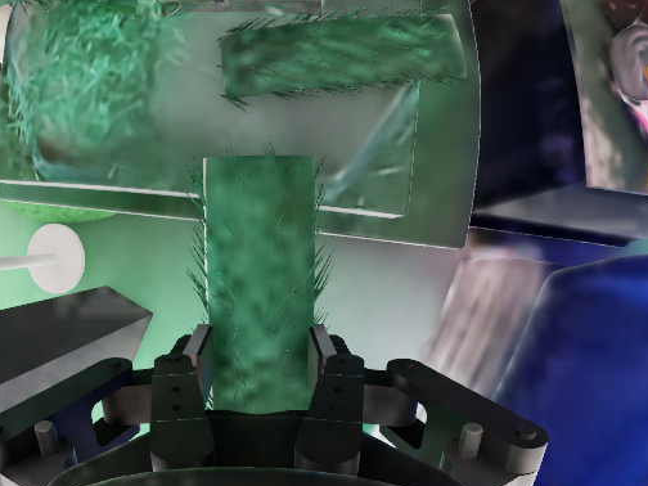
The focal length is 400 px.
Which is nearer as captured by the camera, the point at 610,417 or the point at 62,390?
the point at 62,390

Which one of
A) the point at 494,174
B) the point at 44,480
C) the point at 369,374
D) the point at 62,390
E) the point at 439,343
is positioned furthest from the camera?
the point at 439,343

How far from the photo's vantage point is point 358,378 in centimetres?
10.0

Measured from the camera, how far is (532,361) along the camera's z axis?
0.447 metres

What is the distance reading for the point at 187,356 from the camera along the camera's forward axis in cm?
12.0

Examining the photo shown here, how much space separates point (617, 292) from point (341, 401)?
0.382 m

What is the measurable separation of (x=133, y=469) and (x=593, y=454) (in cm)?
37.2

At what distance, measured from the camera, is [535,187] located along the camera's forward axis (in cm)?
56.8

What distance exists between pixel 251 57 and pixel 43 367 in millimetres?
502

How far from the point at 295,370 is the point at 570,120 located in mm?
524

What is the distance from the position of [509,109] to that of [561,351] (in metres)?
0.414

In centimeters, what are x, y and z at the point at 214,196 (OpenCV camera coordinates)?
(-4.2, -1.8, 14.9)

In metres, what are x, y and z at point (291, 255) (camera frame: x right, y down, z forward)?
(-0.012, 0.005, 0.153)

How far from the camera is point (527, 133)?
0.574 meters

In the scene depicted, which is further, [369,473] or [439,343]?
[439,343]

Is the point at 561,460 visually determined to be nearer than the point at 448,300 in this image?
Yes

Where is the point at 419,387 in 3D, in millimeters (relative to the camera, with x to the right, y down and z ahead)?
(27, 40, 105)

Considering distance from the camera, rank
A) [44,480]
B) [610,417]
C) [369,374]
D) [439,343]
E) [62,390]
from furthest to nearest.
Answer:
[439,343]
[610,417]
[369,374]
[62,390]
[44,480]

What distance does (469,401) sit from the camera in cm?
9.6

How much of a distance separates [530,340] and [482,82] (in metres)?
0.489

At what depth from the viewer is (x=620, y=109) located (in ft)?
1.259

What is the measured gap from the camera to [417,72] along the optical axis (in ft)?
0.695

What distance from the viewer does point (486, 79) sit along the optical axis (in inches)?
27.19
